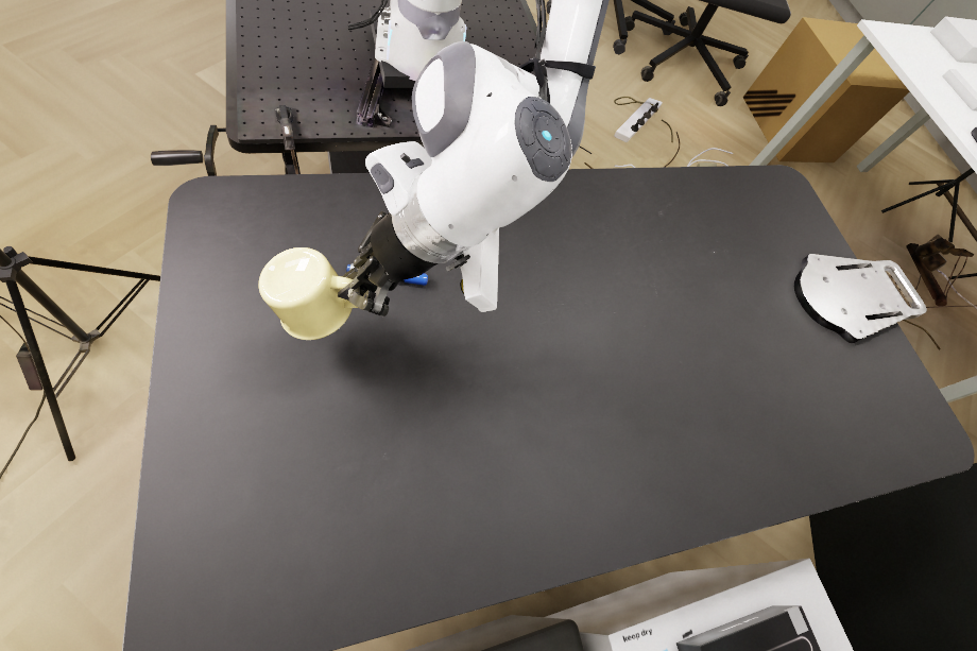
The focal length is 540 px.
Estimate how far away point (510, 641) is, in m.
0.882
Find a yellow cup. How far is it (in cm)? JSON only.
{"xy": [306, 313], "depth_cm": 64.4}
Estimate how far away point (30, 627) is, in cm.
109.6
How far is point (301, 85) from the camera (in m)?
1.027
